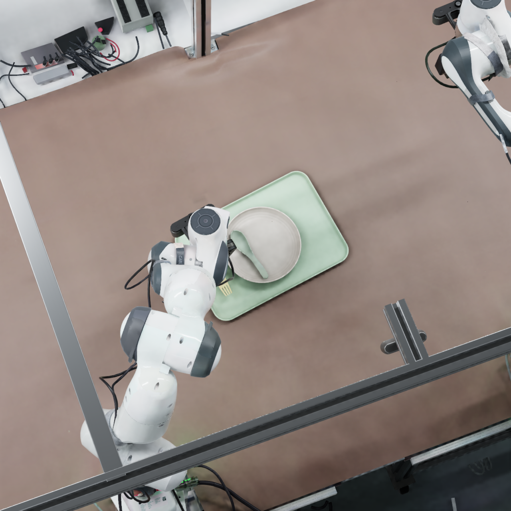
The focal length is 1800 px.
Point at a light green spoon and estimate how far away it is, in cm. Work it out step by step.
Location: (238, 235)
Endpoints: (233, 230), (265, 278)
Size in pixels = sqrt((265 - 233)**2 + (278 - 230)**2) = 58 px
Real size ~ 14.7 cm
Depth = focal length * real size / size in pixels = 1800 * 14.7 / 58 = 456.2 cm
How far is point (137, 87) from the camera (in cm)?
461.4
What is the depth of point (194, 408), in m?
4.40
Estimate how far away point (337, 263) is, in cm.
448.7
